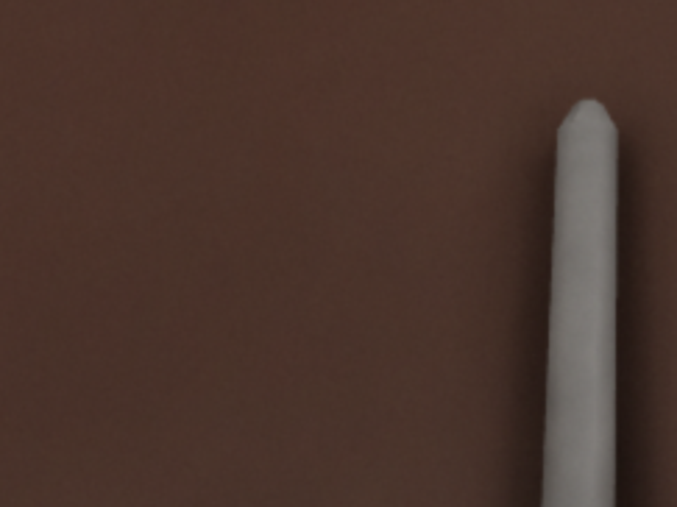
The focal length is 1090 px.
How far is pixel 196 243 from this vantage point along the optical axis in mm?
117

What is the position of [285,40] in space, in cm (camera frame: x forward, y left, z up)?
(12.6, 0.5, 2.4)

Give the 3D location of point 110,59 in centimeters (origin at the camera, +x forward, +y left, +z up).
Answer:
(13.0, 2.4, 2.1)

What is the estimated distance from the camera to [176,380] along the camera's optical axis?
0.363 feet

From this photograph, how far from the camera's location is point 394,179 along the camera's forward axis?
115 mm

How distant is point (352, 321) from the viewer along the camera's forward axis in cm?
10.9

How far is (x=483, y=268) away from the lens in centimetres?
10.9

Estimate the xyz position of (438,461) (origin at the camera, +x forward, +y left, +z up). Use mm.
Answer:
(101, -9, -19)

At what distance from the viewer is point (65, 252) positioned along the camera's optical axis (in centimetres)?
12.0

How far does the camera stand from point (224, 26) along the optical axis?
129 millimetres

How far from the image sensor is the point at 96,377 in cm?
11.3

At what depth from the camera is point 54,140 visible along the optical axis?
0.126 m
